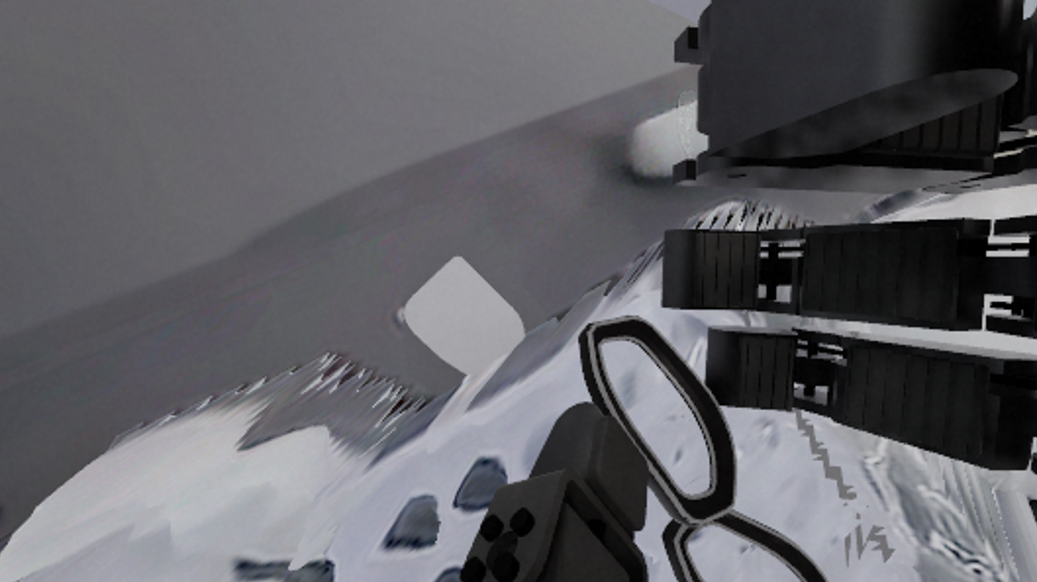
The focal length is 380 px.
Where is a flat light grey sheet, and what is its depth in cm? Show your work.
Pixel: (481, 324)
Endpoints: (425, 282), (499, 356)
Apparent size = sqrt((499 - 425)^2 + (356 - 282)^2) = 105 px
True size ≈ 4.2 cm
Depth = focal length * true size / apparent size = 380 * 4.2 / 105 = 15.2 cm
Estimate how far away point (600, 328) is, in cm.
11.2
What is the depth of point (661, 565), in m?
0.12
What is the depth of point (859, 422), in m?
0.10
